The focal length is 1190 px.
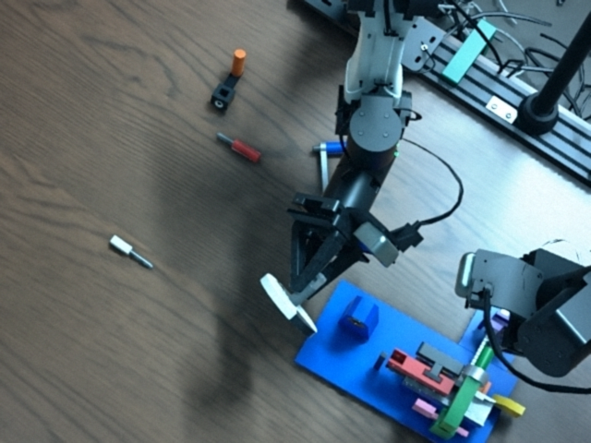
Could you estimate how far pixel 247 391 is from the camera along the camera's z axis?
1.458m

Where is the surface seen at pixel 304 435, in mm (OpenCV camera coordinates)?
(11, 260, 1445)

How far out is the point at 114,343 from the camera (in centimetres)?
146.9

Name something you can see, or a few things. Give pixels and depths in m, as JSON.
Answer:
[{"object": "pink block", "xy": [428, 413], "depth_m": 1.390}, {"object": "blue-handled silver bar", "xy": [329, 146], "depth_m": 1.538}, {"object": "red slotted block", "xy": [402, 365], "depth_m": 1.396}, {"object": "white disc", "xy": [290, 305], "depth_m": 1.292}, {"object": "yellow angular block", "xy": [511, 407], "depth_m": 1.418}, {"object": "grey ring", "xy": [476, 374], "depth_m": 1.367}]

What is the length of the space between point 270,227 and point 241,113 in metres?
0.162

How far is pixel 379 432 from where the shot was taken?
1.449m

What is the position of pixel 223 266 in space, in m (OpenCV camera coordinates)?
(-0.092, 0.057, 1.503)

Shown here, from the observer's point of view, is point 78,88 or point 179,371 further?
point 78,88

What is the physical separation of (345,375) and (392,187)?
0.255 metres

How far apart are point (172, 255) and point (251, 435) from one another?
248mm

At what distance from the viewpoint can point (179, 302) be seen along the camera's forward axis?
1.487 meters

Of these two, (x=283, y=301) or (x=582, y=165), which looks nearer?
(x=283, y=301)

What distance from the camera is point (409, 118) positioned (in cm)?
139.0

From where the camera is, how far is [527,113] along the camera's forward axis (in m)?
1.525

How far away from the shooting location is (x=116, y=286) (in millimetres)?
1490

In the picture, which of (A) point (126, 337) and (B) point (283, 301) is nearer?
(B) point (283, 301)

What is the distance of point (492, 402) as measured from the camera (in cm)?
140.9

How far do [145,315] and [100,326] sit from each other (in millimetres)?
57
